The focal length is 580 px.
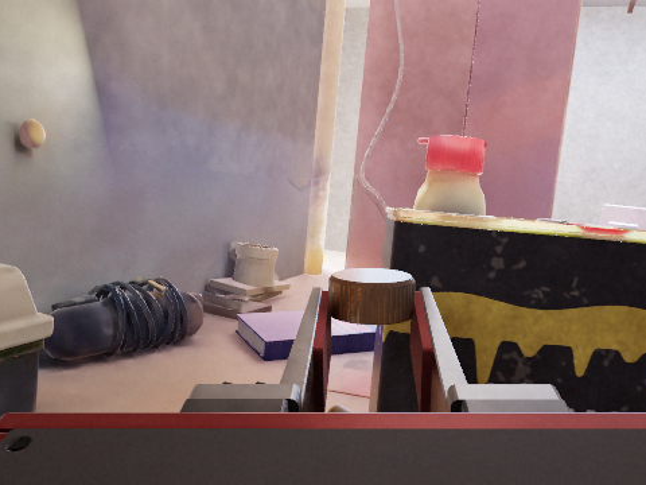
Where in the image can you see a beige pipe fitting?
(248, 266)

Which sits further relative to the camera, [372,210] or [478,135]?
[372,210]

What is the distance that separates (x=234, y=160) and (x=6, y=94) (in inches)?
18.38

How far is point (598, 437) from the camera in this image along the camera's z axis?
111mm

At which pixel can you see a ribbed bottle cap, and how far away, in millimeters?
(374, 307), 184 millimeters

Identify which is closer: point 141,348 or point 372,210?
point 141,348

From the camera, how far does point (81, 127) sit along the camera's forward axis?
76.5 centimetres

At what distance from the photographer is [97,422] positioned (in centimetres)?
12.3

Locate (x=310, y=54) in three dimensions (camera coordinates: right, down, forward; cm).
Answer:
(-2.8, -42.7, 131.4)

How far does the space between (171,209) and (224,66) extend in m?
0.28

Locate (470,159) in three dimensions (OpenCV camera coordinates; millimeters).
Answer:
(75, -42, 289)

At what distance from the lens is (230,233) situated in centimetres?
111.5

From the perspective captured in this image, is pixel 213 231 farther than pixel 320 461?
Yes

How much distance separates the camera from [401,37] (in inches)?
55.57

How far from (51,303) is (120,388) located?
0.582 feet

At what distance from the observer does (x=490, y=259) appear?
0.27 metres

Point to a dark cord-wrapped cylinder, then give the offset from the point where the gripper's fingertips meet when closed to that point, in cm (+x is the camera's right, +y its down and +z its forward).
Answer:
[90, 332], offset (-29.6, 8.0, 50.7)

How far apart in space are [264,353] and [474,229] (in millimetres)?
555

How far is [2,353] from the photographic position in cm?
49.5

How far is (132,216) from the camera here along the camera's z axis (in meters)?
0.87
